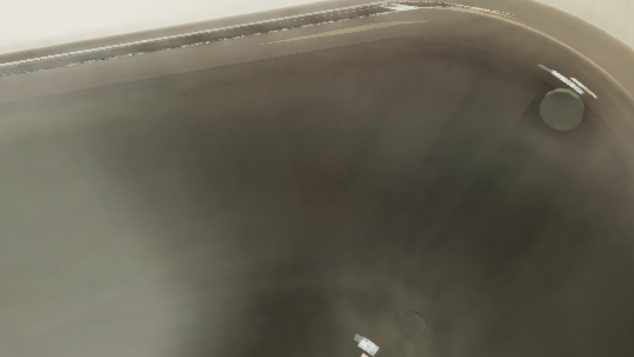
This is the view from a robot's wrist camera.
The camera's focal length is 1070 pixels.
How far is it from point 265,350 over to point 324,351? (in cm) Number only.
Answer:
1.0
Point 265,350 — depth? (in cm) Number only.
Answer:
18.3
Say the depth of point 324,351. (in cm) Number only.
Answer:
18.4
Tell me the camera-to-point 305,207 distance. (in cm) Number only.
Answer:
16.3
